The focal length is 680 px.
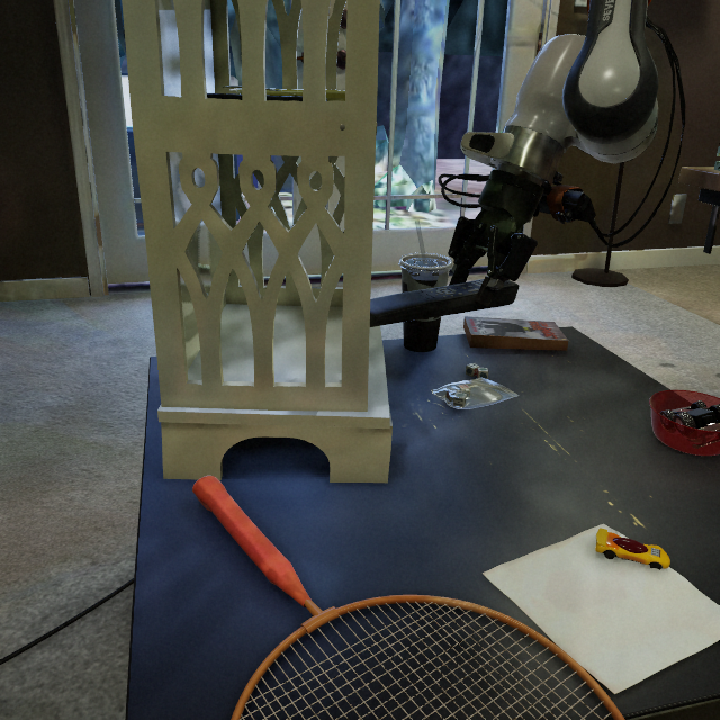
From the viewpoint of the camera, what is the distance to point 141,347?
2.193 metres

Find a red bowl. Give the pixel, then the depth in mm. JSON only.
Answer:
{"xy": [709, 447], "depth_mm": 858}

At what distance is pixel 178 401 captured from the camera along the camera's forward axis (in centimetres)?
76.7

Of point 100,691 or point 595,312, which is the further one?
point 595,312

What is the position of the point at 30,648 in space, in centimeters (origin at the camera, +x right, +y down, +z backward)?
(-51.2, 44.9, -105.4)

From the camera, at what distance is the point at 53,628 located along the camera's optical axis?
3.586 feet

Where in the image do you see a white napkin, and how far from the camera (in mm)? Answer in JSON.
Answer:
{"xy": [620, 627], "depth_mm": 598}

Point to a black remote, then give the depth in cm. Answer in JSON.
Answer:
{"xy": [461, 295], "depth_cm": 89.4}

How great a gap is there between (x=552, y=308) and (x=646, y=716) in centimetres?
227.3

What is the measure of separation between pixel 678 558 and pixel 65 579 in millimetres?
1003

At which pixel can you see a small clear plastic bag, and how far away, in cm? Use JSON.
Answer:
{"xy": [474, 395], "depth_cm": 98.8}

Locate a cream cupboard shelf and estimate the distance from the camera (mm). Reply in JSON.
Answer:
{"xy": [189, 188], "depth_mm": 676}

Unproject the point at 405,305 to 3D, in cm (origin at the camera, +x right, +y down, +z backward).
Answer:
(5.8, -6.9, -85.8)

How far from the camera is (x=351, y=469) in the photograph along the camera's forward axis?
0.793m

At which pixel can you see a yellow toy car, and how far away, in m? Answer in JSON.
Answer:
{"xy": [608, 541], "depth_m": 0.682}

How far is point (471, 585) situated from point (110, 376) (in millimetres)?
1585

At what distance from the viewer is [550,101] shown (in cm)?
84.3

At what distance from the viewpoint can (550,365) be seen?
114.5cm

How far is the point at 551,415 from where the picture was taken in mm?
973

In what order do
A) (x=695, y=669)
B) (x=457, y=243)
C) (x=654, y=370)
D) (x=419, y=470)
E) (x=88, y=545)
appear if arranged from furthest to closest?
1. (x=654, y=370)
2. (x=88, y=545)
3. (x=457, y=243)
4. (x=419, y=470)
5. (x=695, y=669)

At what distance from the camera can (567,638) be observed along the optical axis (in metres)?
0.584

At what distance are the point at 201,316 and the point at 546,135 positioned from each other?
0.482 meters

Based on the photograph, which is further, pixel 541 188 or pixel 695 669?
pixel 541 188
